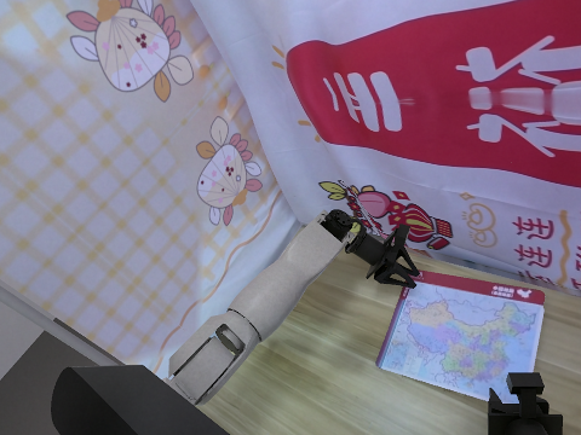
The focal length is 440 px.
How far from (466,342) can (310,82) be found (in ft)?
2.026

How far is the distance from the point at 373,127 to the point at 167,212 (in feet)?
1.581

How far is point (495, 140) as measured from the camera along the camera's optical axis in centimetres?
76.7

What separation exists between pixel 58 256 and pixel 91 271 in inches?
3.05

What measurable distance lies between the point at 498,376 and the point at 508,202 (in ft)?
1.078

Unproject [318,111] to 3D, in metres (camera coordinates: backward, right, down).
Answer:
(-0.949, 0.060, -0.228)

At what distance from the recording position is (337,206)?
1213 millimetres

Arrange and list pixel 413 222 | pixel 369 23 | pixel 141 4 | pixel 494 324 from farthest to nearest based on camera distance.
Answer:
1. pixel 413 222
2. pixel 494 324
3. pixel 141 4
4. pixel 369 23

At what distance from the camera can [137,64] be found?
33.62 inches

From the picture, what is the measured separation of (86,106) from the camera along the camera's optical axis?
2.610 feet

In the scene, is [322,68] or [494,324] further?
[494,324]

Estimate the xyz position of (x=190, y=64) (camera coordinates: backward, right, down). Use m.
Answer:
(-0.951, -0.220, -0.337)

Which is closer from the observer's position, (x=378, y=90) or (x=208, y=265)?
(x=378, y=90)

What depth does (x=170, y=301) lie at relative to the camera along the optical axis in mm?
1048

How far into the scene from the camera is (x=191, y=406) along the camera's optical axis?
21.6cm

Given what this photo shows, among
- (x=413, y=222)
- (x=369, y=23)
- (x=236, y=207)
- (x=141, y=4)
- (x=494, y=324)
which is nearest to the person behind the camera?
(x=369, y=23)

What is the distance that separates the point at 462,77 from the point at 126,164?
25.08 inches

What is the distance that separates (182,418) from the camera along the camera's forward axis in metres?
0.200

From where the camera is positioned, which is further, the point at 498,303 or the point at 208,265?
the point at 208,265

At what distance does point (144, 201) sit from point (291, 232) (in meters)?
0.534

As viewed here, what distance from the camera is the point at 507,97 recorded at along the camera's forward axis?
69.1cm

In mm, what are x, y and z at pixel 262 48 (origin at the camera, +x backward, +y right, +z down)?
(-907, -60, -350)

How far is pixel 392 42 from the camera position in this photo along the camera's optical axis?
709 millimetres
